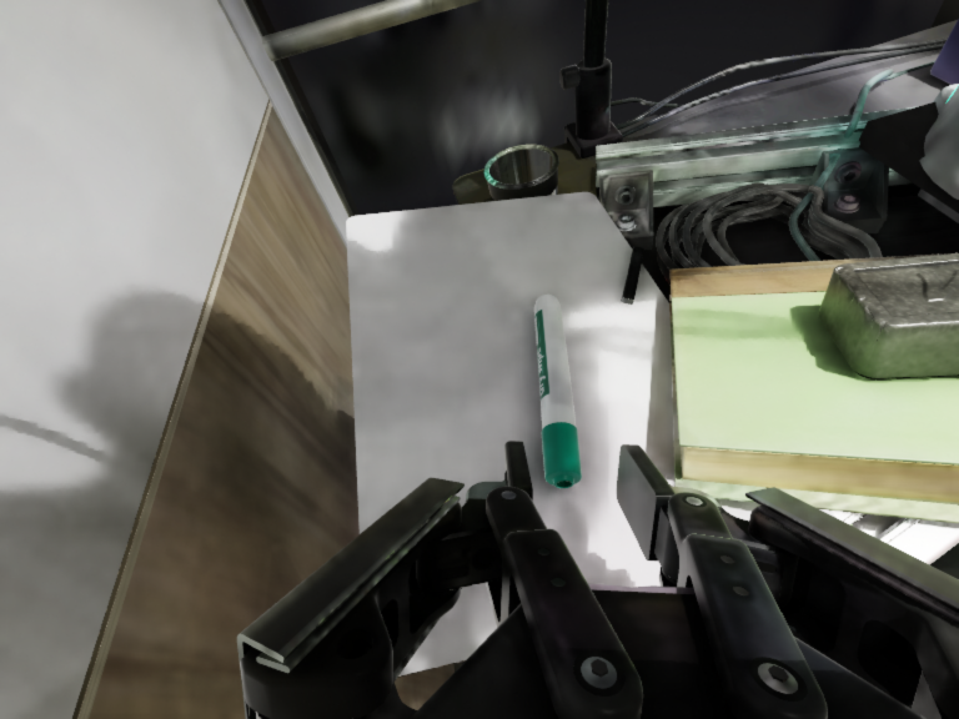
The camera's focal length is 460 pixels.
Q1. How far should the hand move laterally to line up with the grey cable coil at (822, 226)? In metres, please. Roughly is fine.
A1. To be in line with the grey cable coil at (822, 226), the fingertips should slide 0.20 metres right.

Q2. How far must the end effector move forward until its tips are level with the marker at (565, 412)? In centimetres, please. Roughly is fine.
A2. Along where the gripper points, the separation between its tips and the marker at (565, 412) is 5 centimetres.

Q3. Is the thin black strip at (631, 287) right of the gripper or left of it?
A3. The lateral correction needed for the thin black strip at (631, 287) is to the right.

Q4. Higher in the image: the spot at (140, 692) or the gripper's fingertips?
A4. In the image, the gripper's fingertips appear higher than the spot at (140, 692).

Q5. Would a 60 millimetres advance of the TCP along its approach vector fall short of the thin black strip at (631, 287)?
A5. yes

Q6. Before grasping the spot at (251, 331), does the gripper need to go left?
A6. yes

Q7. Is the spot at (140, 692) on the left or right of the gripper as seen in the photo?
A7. In the photo, the spot at (140, 692) is found to the left of the gripper.

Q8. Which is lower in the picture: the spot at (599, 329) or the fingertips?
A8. In the picture, the fingertips appear lower than the spot at (599, 329).

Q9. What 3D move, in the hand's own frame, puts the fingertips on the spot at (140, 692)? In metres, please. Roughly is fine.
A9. In gripper coordinates, the offset from the fingertips to the spot at (140, 692) is 0.23 metres left, 0.18 metres down and 0.06 metres forward.

